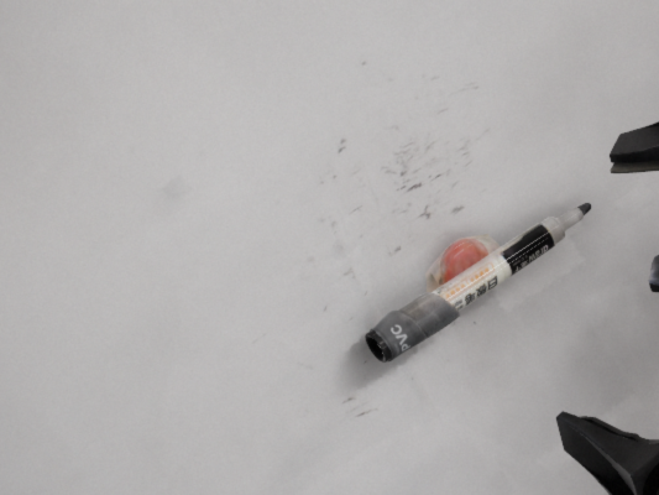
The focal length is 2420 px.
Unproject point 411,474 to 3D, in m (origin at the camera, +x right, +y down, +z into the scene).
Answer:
(0.042, 0.117, 1.255)

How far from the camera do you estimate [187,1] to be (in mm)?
1109

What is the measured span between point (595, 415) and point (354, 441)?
153 mm

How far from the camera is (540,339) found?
1.274 meters

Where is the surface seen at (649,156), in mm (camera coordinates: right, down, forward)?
(152, -43, 1147)

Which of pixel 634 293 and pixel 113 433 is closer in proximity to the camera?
pixel 113 433

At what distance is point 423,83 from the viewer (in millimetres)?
1189

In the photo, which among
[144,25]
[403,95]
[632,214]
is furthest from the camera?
[632,214]

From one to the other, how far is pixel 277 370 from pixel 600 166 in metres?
0.207

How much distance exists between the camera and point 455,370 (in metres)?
1.250

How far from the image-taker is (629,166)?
3.779ft

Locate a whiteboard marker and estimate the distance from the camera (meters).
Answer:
(484, 256), 1.213 meters

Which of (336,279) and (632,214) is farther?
(632,214)

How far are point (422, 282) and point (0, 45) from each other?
269 mm

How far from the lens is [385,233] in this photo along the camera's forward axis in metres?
1.203

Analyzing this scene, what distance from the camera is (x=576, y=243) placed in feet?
4.158

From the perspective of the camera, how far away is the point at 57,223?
1.107 m

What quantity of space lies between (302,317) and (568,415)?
198 millimetres
